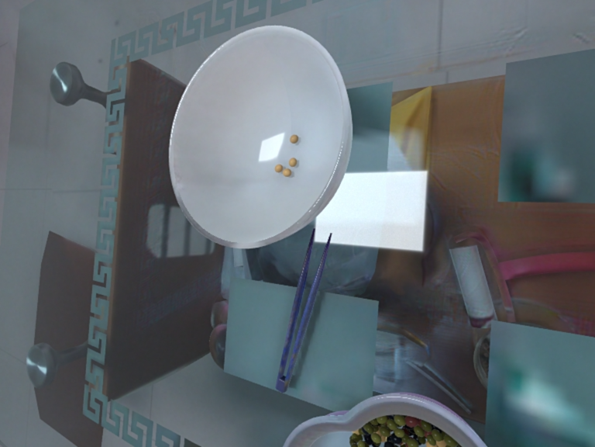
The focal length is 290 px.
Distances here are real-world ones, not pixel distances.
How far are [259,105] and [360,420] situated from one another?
203 mm

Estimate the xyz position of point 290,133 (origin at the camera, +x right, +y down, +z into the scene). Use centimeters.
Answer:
(-0.5, -6.4, 20.5)

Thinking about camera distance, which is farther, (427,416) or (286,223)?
(286,223)

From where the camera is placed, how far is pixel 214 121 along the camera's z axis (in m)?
0.203

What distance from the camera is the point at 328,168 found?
183mm

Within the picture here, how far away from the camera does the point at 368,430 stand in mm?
159

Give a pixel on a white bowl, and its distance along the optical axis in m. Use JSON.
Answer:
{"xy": [240, 100], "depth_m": 0.201}

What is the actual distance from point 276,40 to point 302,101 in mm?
40

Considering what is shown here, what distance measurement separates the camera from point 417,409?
0.142 meters

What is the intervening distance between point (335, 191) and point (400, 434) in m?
0.129

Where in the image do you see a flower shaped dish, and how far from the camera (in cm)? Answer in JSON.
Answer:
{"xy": [393, 403], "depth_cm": 14.7}

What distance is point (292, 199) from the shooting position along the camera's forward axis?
0.198m

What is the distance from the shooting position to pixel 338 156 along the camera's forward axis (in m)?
0.134

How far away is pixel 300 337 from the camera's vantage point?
196 millimetres

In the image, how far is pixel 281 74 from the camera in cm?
18.5

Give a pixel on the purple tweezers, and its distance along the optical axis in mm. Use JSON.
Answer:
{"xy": [284, 384], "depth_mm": 200}

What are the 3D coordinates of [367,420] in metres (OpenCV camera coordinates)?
(0.038, 0.106, 0.156)

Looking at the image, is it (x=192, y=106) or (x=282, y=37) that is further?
(x=192, y=106)

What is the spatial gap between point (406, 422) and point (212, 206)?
0.545ft
